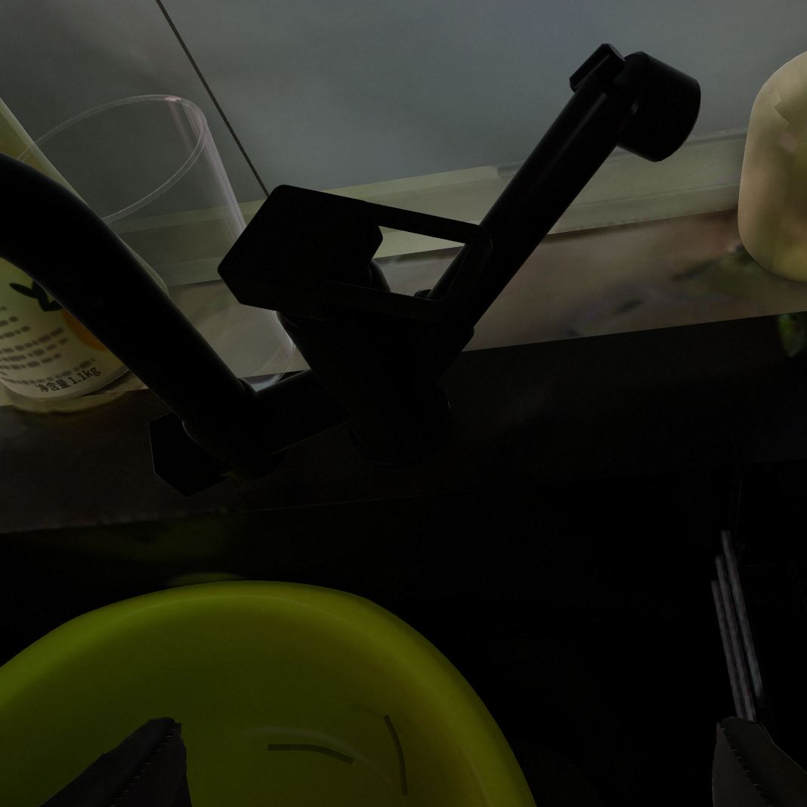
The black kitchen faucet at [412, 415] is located 22.3 cm from the end effector's fingertips.
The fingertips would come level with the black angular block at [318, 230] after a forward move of 17.3 cm.
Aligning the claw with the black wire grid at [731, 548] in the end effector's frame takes 10.5 cm right and 10.0 cm down.
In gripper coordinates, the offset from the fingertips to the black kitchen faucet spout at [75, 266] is 11.0 cm left, 3.1 cm up and 13.3 cm forward.
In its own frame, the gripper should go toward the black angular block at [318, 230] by 5.0 cm left and 3.4 cm up.
